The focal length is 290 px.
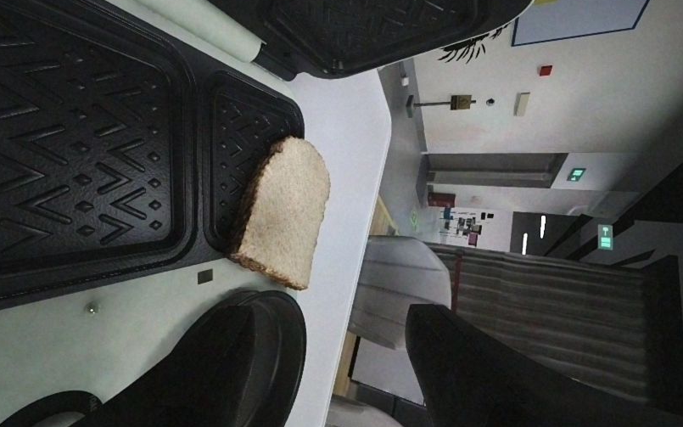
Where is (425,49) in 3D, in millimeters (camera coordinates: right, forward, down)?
(65, 242, -129)

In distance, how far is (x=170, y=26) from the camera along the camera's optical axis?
0.548 ft

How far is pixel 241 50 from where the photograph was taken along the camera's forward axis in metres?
0.200

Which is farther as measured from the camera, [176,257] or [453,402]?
[176,257]

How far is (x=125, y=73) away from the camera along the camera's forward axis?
0.151 m

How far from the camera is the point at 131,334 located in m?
0.155

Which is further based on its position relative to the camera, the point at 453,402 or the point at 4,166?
the point at 4,166

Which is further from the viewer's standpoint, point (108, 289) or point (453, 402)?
point (108, 289)

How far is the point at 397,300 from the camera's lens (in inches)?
51.41

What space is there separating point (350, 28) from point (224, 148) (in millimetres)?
124

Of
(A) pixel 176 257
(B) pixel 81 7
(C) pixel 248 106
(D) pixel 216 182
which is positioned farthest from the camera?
(C) pixel 248 106

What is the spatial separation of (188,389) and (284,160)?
21.0cm

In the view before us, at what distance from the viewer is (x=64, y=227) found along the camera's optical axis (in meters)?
0.131

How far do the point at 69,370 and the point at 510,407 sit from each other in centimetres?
18.4

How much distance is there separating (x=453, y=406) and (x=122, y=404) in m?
0.078

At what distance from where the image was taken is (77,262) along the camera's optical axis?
130mm

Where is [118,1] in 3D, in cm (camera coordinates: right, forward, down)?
(-10.8, 14.3, -10.2)

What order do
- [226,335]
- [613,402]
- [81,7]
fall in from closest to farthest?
1. [613,402]
2. [226,335]
3. [81,7]

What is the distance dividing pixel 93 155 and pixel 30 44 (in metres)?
0.047

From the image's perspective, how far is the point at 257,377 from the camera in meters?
0.274

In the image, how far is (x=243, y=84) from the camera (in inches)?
8.71

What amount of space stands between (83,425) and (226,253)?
16.1 centimetres

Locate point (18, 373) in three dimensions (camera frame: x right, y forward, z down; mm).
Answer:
(-138, 113, 68)
